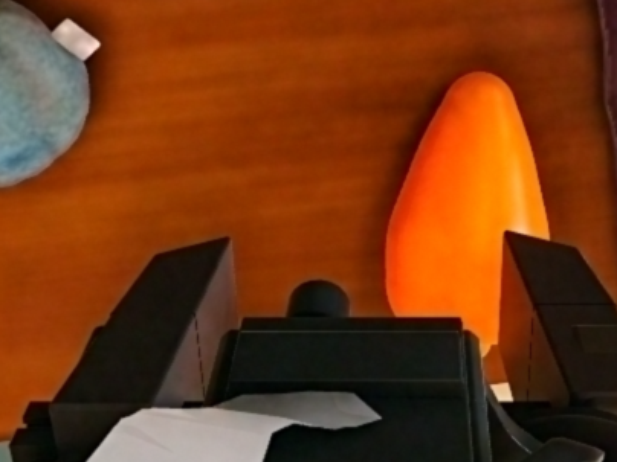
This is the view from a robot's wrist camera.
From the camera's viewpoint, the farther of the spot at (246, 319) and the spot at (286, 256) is the spot at (286, 256).
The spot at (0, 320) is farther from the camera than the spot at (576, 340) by 10.4 cm.
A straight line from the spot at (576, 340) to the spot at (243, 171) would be 10.4 cm long.
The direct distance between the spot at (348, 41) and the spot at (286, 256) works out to 5.1 cm.
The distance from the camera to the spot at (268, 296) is 24.8 cm.
